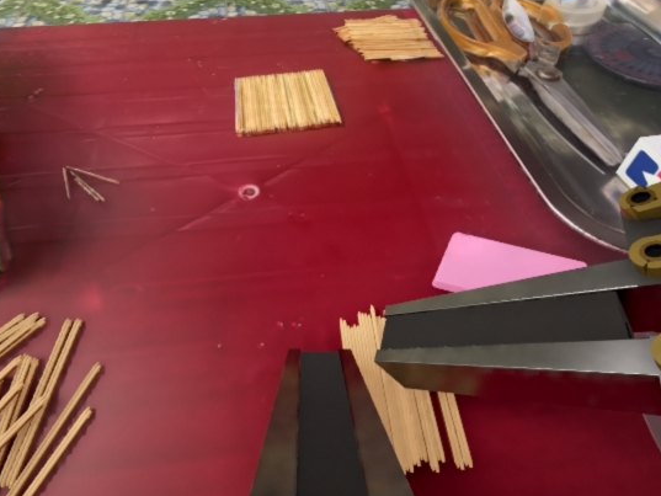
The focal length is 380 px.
how far is it point column 416, row 347 to the orange handled scissors located at column 545, row 60
Answer: 0.251 metres.
Estimate, in the real 3D scene, the distance from the square toothpick panel located at column 300, row 91 to point column 609, row 113.
Answer: 0.199 metres.
i need the depth for the orange handled scissors located at column 545, row 60
Answer: 0.274 metres.
